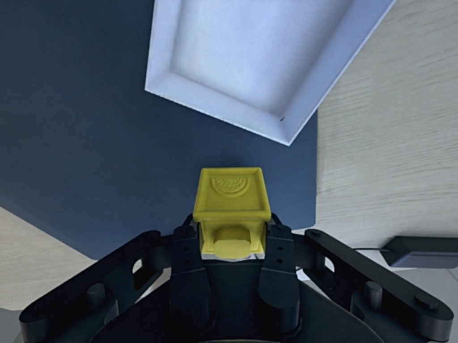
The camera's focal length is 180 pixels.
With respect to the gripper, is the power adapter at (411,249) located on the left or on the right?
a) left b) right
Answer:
b
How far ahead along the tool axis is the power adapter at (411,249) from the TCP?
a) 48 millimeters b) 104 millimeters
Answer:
b
